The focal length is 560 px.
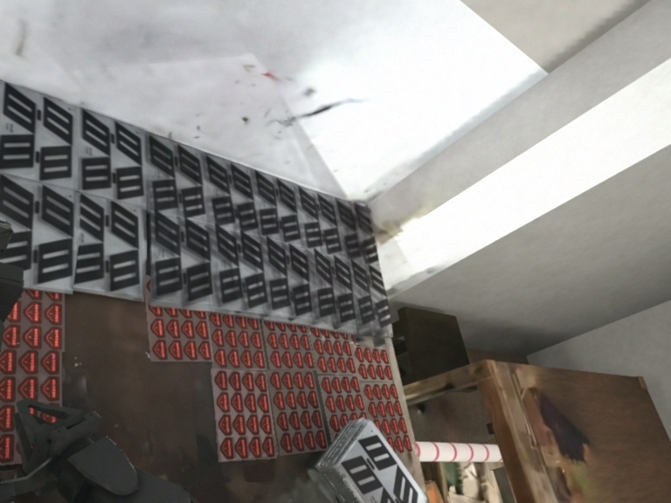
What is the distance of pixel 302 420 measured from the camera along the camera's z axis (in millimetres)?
1102

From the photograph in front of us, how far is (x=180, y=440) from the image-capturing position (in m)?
0.917

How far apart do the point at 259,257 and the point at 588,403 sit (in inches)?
56.39

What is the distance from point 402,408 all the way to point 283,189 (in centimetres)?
60.1

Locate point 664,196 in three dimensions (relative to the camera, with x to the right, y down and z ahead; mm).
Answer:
(1116, -188, 1895)

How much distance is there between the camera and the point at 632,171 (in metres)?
1.704

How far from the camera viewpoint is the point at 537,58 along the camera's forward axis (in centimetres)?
119.0

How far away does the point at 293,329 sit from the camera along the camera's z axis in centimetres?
119.9

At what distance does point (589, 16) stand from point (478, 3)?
254mm

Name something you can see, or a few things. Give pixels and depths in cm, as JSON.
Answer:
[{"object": "red sticker sheet", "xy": [331, 361], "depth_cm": 123.2}]

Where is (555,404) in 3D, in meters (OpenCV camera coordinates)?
(0.721, 0.503, 1.833)

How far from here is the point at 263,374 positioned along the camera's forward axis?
108.7 centimetres

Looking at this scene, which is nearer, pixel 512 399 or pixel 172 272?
pixel 172 272

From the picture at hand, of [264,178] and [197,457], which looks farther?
[264,178]

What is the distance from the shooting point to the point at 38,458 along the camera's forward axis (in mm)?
666

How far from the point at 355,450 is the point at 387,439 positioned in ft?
0.779

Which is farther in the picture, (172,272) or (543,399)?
(543,399)

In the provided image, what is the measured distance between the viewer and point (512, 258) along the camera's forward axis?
7.020ft
